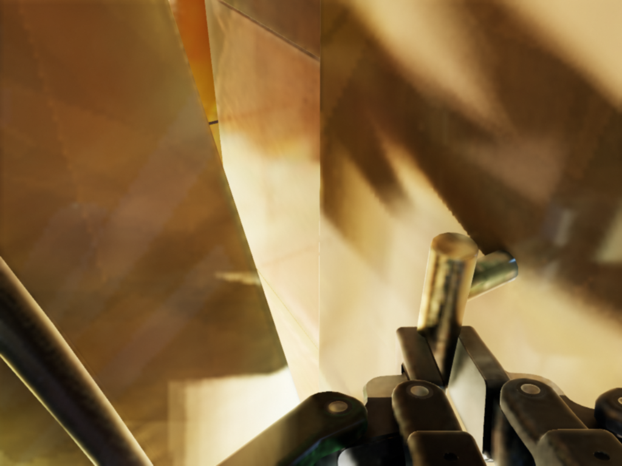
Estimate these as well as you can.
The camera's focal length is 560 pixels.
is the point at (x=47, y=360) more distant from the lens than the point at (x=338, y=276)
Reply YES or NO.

NO.

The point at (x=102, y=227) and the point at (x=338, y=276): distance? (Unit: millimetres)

roughly 175 mm

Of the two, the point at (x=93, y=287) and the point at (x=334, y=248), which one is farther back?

The point at (x=334, y=248) is more distant.

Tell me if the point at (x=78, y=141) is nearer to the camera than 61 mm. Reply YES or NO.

NO.

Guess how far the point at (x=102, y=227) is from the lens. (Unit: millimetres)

Estimated at 96 mm.

